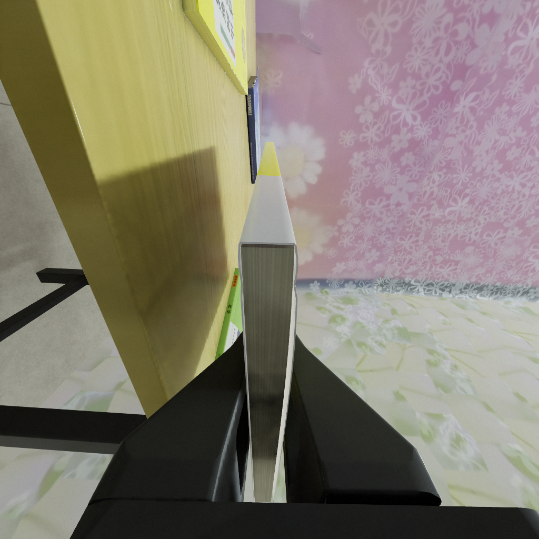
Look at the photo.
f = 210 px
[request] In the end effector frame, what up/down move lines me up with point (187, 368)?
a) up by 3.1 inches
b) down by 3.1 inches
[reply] b) down by 3.1 inches
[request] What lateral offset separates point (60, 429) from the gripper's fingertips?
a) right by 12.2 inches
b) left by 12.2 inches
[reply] b) left by 12.2 inches
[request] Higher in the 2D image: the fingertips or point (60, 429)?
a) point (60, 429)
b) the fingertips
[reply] b) the fingertips
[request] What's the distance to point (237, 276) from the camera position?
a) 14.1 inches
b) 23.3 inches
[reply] a) 14.1 inches
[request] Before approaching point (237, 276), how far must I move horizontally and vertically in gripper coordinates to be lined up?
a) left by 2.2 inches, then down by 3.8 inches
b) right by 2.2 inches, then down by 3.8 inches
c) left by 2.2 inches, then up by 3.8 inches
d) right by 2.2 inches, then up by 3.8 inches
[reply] a) left by 2.2 inches, then down by 3.8 inches
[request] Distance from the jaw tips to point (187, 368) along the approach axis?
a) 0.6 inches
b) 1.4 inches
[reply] b) 1.4 inches
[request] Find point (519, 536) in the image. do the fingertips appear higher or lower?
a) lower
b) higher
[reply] b) higher
